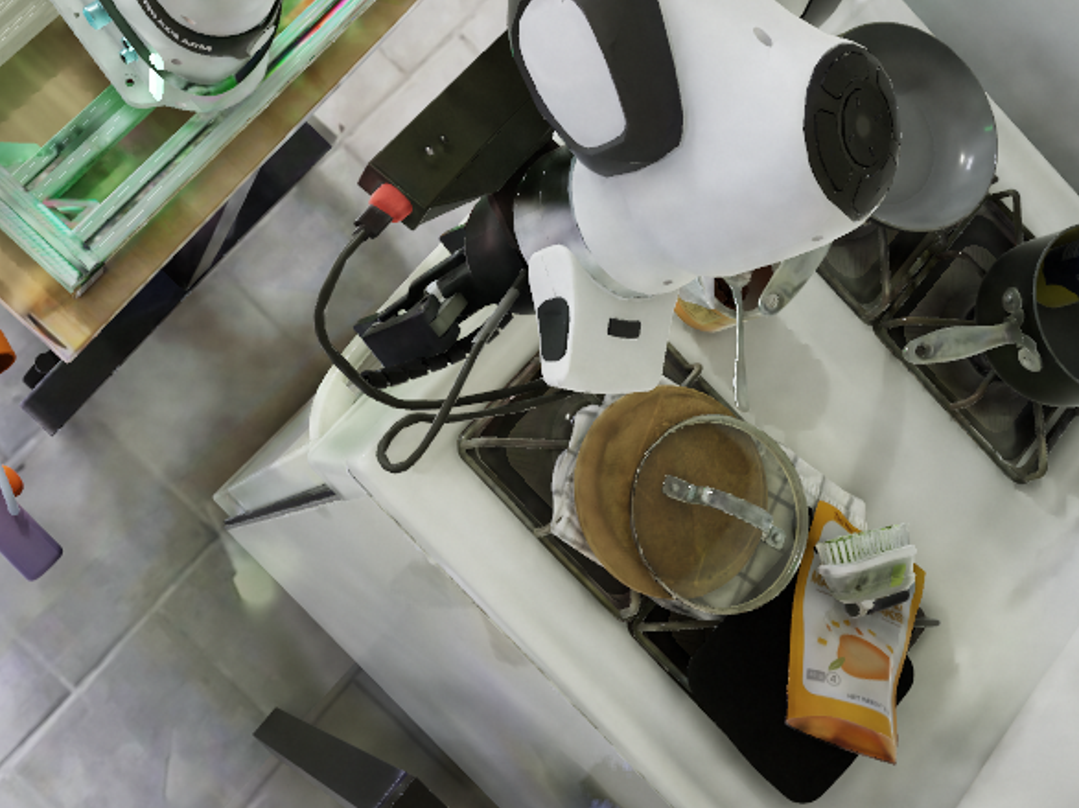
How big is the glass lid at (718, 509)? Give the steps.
Physical span ≈ 16.8 cm
Edge pixels: (718, 414), (718, 614)
Span in the image = 614 − 414 = 200 px
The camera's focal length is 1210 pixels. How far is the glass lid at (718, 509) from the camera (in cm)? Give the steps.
Depth = focal length × physical span / span in the image = 1210 × 16.8 / 200 = 101.6 cm
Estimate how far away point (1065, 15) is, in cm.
116.3
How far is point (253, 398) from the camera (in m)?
1.91
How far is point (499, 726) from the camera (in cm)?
136.7
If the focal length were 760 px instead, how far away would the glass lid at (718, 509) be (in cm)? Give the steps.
Depth = focal length × physical span / span in the image = 760 × 16.8 / 200 = 63.8 cm
